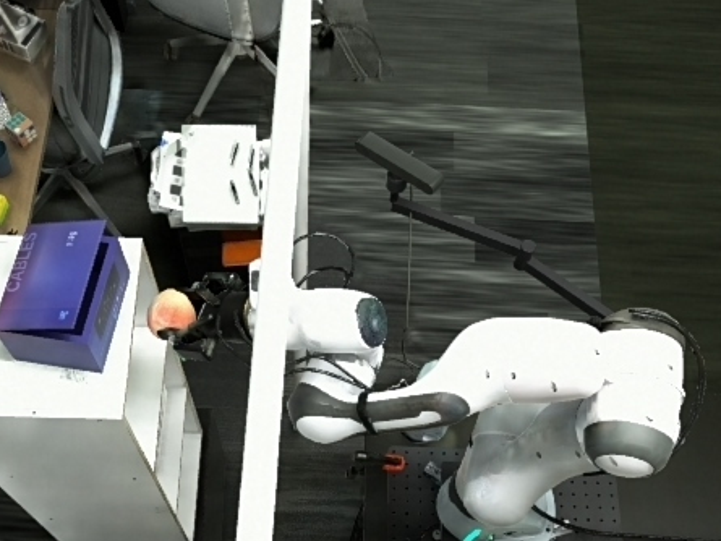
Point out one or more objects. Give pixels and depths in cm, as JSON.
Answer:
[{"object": "white shelf", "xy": [59, 467], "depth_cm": 151.6}]

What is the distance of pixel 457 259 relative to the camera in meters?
3.11

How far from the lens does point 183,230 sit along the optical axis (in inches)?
101.48

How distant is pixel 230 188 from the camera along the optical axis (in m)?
2.43

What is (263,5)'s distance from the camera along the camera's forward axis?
2981mm

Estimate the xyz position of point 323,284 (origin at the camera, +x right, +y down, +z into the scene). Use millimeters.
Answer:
(-126, 54, 3037)

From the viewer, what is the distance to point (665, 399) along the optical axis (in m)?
1.10

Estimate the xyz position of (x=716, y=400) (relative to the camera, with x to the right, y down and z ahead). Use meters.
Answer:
(0.744, 0.279, 1.932)

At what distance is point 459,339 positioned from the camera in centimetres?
117.1

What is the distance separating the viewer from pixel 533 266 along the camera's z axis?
5.643 ft

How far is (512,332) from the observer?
3.707ft
